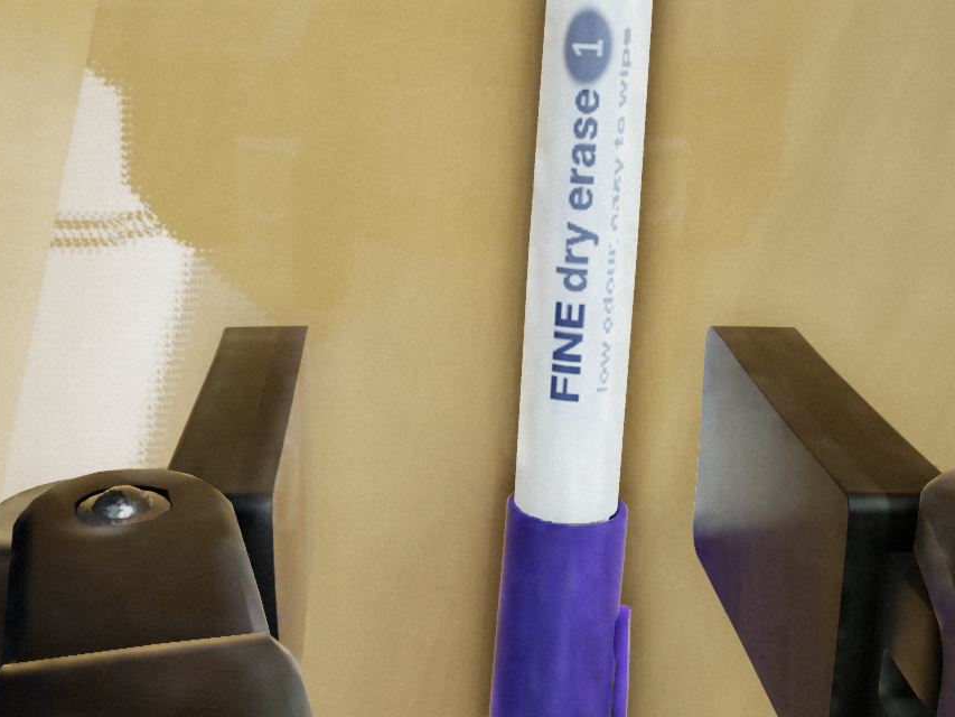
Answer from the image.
Moving straight along its axis, the tool tip reaches the level of the spot at <517, 425> after 4 centimetres.
Along the camera's viewing axis, the spot at <436, 678> is 17 centimetres out.
The sideways and vertical offset from the gripper's axis to the spot at <436, 678> is 0 centimetres left and 5 centimetres down.
Straight-line range from the fingertips to the spot at <526, 473>: 3 centimetres.
